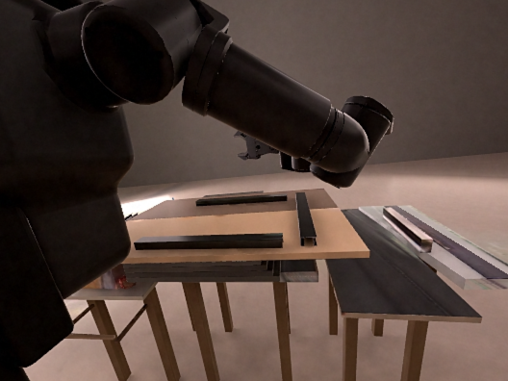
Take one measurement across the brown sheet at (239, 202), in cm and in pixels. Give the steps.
Actual size ≈ 81.2 cm
Endpoints: (148, 209), (330, 197)
Apparent size = √((330 − 148)² + (209 − 197)²) = 182 px
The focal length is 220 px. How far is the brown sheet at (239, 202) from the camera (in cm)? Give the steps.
Distance from the camera = focal length × actual size / apparent size = 220 × 81.2 / 182 = 98.2 cm
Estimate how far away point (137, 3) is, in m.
0.200
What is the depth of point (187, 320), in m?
1.626
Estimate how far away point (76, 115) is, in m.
0.264
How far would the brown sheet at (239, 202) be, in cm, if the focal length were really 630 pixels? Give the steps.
Distance from the camera = focal length × actual size / apparent size = 630 × 81.2 / 182 = 281.1 cm
